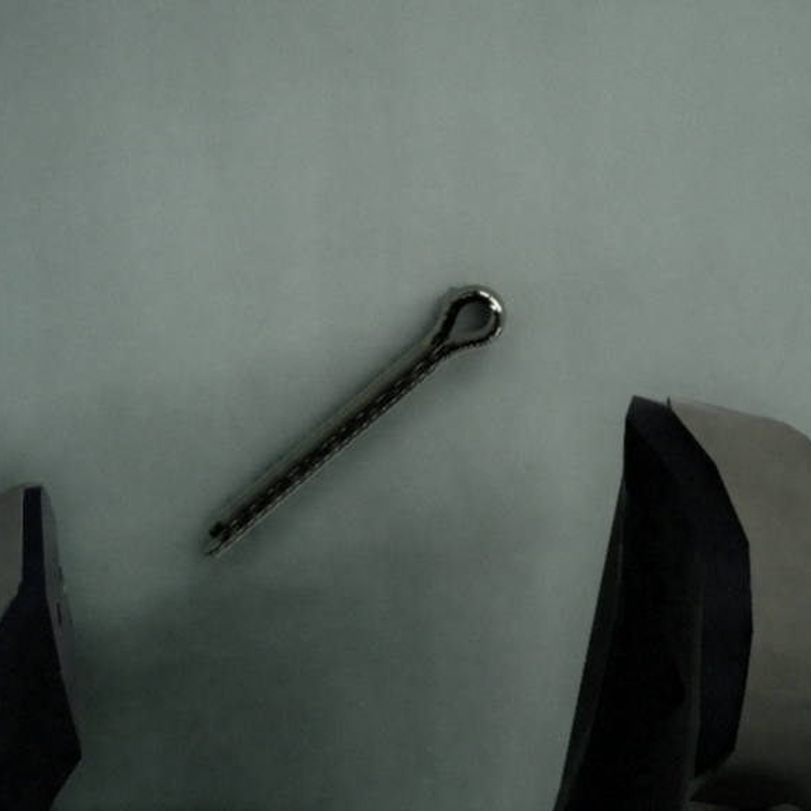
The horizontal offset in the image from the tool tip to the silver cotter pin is 8 mm to the right.
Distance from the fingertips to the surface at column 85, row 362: 30 mm.
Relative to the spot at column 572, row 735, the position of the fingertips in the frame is higher.
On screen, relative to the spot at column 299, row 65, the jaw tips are lower.
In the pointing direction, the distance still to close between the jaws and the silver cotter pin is 13 mm.
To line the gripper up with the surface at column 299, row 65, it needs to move 2 mm to the left.
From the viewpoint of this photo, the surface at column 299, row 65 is 128 mm away.
